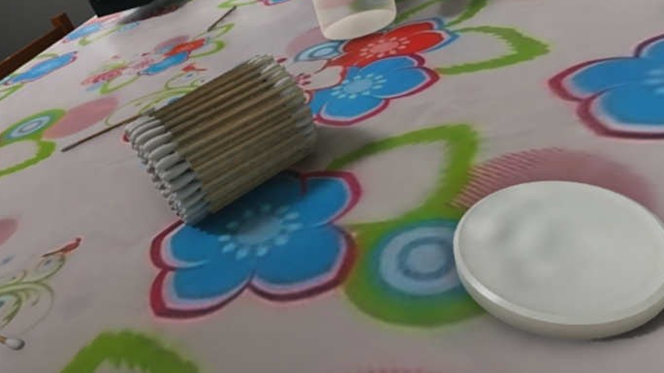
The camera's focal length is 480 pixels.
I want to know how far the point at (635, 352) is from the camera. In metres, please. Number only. 0.112
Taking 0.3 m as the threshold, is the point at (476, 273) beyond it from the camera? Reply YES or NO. NO
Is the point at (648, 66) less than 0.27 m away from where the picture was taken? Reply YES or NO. YES
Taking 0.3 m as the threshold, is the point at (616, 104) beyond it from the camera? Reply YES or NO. NO
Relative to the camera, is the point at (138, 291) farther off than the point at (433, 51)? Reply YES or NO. NO
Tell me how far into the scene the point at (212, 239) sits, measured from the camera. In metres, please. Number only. 0.187
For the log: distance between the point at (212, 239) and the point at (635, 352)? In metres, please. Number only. 0.140
